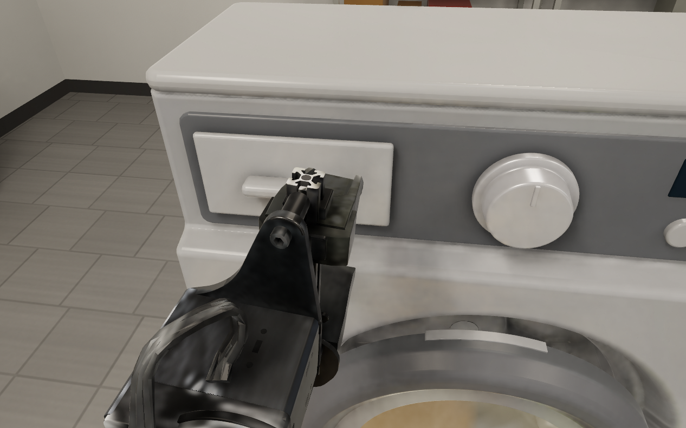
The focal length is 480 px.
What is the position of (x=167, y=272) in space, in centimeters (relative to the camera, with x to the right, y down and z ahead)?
(-73.4, 24.4, 200.4)

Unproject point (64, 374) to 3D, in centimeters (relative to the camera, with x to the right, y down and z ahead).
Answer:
(-93.4, 54.0, 161.2)

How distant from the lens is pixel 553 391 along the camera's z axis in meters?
0.255

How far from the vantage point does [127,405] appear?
0.122 metres

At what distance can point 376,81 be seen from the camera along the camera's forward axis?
21.1cm

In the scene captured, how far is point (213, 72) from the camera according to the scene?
0.221 metres

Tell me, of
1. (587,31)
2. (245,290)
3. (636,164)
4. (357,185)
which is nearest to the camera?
(245,290)

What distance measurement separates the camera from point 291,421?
0.126m

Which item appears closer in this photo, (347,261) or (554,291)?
(347,261)

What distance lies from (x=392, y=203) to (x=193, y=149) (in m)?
0.104

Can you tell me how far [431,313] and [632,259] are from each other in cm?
10.7

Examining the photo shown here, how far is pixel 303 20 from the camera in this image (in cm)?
29.0

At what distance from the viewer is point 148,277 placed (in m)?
1.979

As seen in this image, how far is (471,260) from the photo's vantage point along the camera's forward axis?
254 millimetres

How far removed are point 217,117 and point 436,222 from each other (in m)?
0.121

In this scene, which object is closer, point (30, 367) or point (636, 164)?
point (636, 164)

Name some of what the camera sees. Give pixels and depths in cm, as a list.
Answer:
- washing machine dial (538, 208): 21.3 cm

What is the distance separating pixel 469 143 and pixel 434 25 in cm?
9.8
